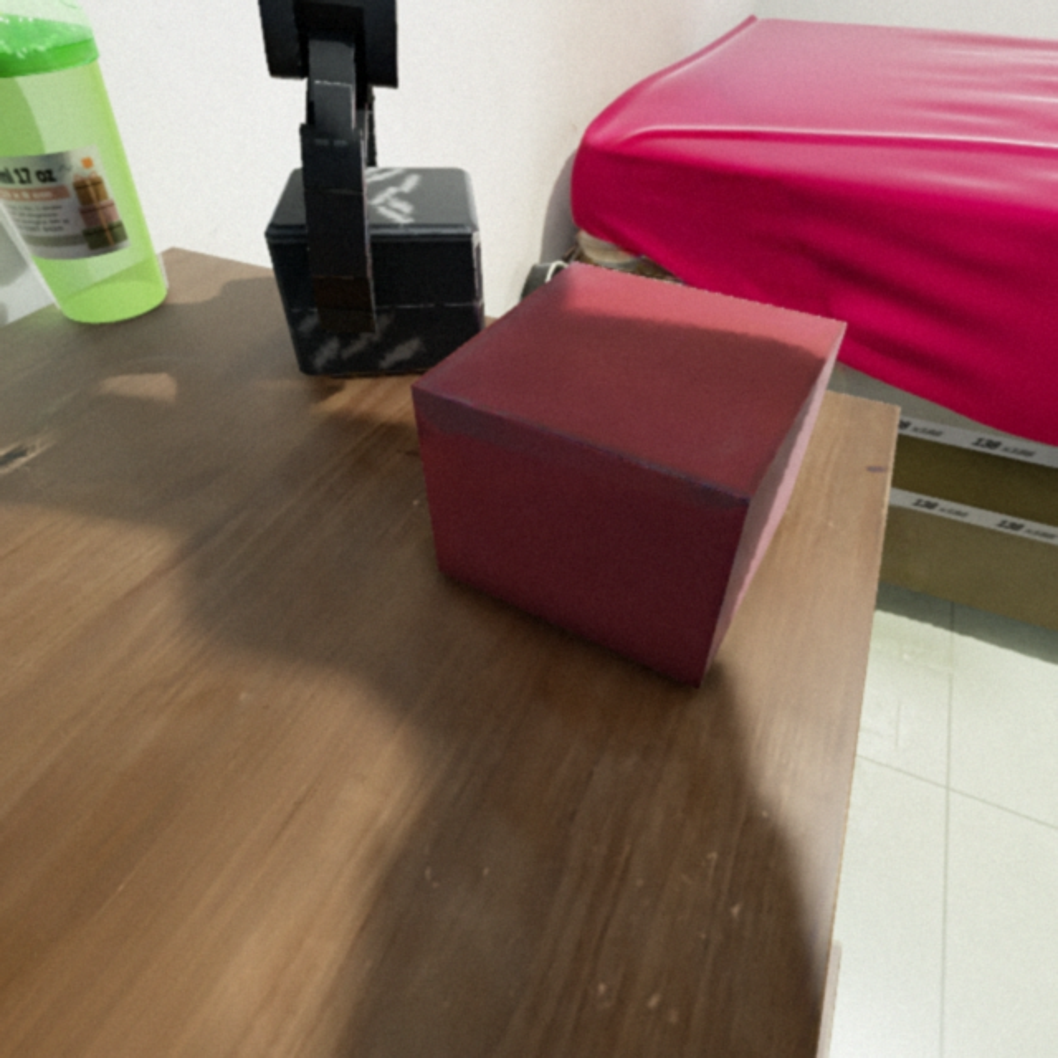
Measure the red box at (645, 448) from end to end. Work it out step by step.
True size ≈ 13.1 cm
Opposite edges: (446, 358), (785, 512)
Size in pixels = sqrt((785 - 446)^2 + (512 - 358)^2) = 372 px
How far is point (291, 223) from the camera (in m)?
0.331
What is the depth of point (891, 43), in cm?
154.1
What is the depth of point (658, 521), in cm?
20.0
